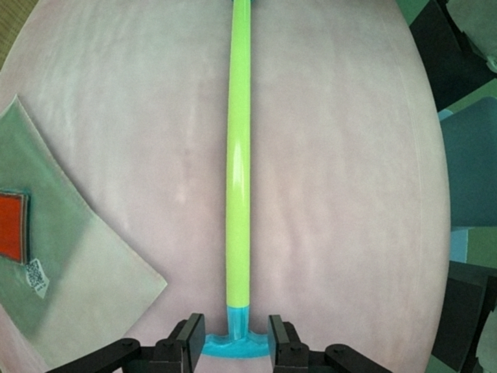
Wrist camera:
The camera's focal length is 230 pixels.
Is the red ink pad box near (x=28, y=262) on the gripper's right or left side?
left
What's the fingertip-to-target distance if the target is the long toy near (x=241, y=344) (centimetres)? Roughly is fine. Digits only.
5
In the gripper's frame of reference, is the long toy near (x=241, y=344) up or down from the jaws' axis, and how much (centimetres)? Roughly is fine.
down by 4
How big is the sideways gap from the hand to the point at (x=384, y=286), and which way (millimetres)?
right by 136
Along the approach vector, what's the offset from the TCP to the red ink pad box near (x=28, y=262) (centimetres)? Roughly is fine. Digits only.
4
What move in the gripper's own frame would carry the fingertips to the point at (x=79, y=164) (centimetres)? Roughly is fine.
left by 17, then up by 12, then forward by 6
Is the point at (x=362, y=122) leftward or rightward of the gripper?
right
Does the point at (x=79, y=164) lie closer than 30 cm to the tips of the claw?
yes
